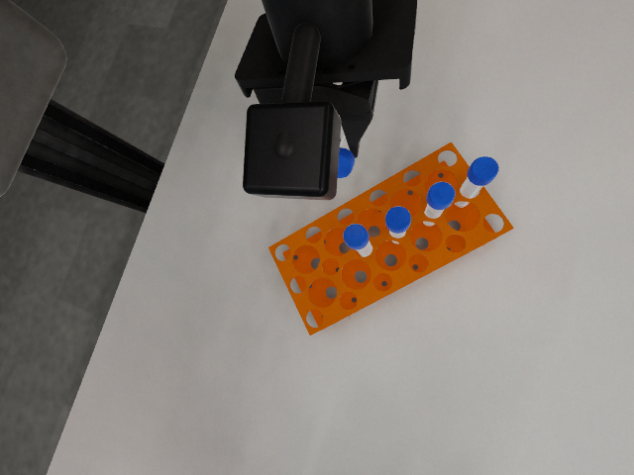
Next, the distance between pixel (54, 370) and the orange test tube rack at (469, 220). [mm] Number only. -> 1733
is pixel (69, 290) more distant from the lens than the orange test tube rack at (469, 220) -> Yes.
distance from camera to pixel (40, 268)? [mm] Number only. -> 1462
Range to pixel (21, 450)? [mm] Number only. -> 1313
Judging from the image, how far is pixel (271, 97) from pixel (40, 268)? [mm] Number only. -> 1804
is pixel (297, 15) nearer to camera compared to pixel (371, 103) -> Yes.
Estimate the true distance between pixel (297, 15) and pixel (69, 290). [mm] Number only. -> 1694
